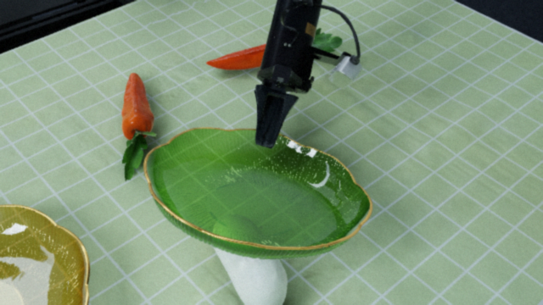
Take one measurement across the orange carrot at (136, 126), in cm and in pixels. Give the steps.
Real size ~ 3.8 cm
Edge pixels: (122, 127), (152, 126)
Size in the image = sqrt((152 - 122)**2 + (127 - 126)**2) = 30 px
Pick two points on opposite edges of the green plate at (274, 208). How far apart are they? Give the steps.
Real size ~ 24.9 cm
Edge pixels: (143, 170), (369, 217)
Size in the image = sqrt((369 - 143)**2 + (217 - 170)**2) = 231 px
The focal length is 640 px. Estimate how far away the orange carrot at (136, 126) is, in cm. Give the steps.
Depth = focal length * real size / size in the image = 640 * 3.8 / 30 = 81.1 cm
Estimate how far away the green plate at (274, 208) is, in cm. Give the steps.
Depth = focal length * real size / size in the image = 640 * 24.9 / 231 = 69.0 cm
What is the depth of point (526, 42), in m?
1.028
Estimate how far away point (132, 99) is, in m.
0.847
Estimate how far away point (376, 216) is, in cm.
75.3
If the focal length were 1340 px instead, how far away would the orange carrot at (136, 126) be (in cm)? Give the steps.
Depth = focal length * real size / size in the image = 1340 * 3.8 / 30 = 169.7 cm
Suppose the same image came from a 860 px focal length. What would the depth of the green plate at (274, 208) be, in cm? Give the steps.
Depth = focal length * real size / size in the image = 860 * 24.9 / 231 = 92.7 cm
